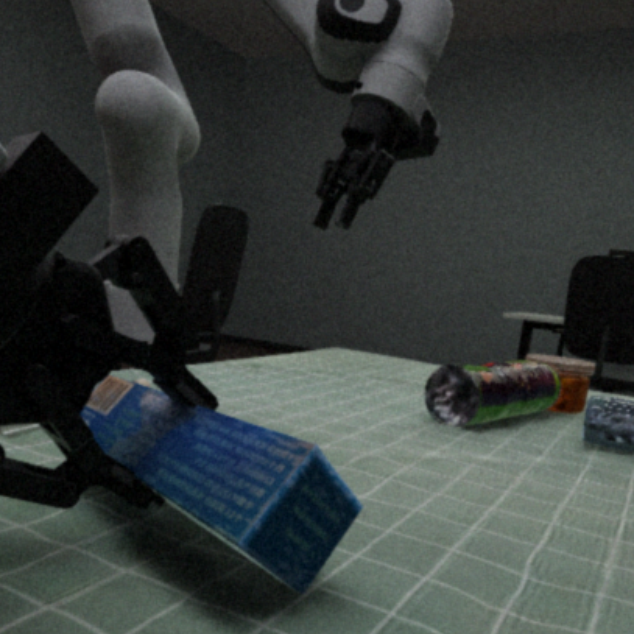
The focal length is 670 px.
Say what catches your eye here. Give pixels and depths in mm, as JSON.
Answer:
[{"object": "green chips can", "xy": [524, 380], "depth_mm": 774}, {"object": "blue cookie box", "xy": [220, 488], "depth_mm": 278}]

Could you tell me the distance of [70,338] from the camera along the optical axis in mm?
280

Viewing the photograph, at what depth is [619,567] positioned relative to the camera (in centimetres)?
38.0

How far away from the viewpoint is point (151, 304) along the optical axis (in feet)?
1.052

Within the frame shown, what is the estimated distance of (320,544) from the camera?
28.0 cm

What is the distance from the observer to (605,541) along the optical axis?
42.1 centimetres

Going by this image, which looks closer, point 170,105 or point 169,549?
point 169,549

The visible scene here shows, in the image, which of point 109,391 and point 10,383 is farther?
point 109,391

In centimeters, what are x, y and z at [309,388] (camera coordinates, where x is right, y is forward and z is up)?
(-1.1, 85.1, -9.2)

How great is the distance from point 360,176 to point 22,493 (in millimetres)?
723

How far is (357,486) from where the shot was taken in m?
0.471

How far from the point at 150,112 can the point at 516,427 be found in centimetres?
62.7

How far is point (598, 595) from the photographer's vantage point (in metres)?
0.340

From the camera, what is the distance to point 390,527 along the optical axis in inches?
15.65

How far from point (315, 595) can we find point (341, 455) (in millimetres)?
239

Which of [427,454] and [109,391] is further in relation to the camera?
[427,454]

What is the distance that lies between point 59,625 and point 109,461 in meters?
0.081

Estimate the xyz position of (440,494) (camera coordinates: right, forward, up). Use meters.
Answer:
(0.087, 0.475, -0.127)
